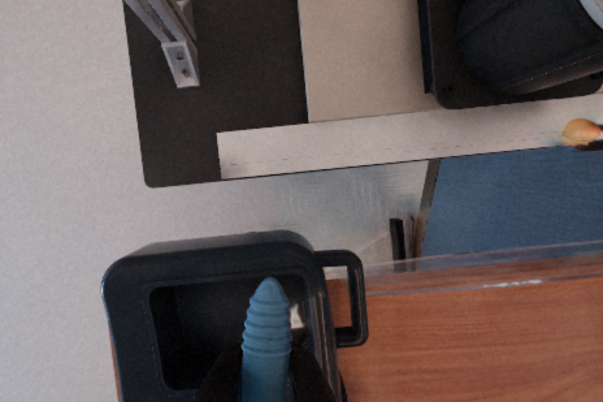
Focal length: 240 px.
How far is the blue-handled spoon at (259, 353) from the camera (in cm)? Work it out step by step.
Actual size ≈ 2.2 cm
Edge pixels: (243, 353), (289, 353)
Size in pixels = 289 - 243 = 46 px
Depth = focal length · actual size / size in pixels = 240 · 2.2 / 46 = 11.5 cm
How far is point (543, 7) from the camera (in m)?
0.121
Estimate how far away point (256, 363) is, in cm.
11.4
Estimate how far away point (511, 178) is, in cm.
46.8
